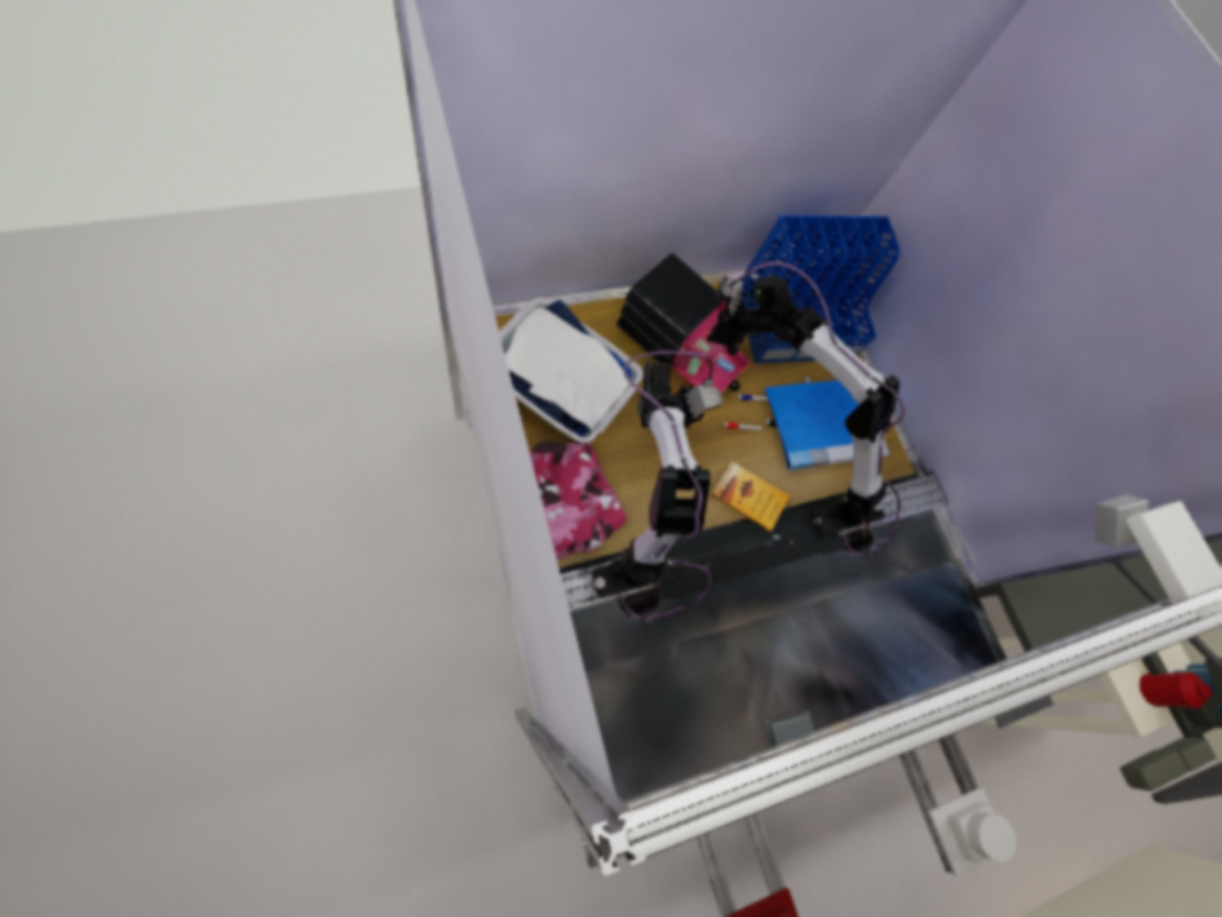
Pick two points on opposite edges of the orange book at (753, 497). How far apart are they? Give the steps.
Actual span ≈ 17.1 cm
Endpoints: (722, 479), (779, 513)
Span in pixels = √((779 - 722)² + (513 - 479)²) = 66 px
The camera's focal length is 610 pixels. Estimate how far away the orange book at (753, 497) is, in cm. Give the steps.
Depth = focal length × actual span / span in pixels = 610 × 17.1 / 66 = 158.0 cm
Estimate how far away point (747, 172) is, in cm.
145.9
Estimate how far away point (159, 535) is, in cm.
201.9
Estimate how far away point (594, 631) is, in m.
1.42
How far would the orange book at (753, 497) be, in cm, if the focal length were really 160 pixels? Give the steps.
Depth = focal length × actual span / span in pixels = 160 × 17.1 / 66 = 41.5 cm
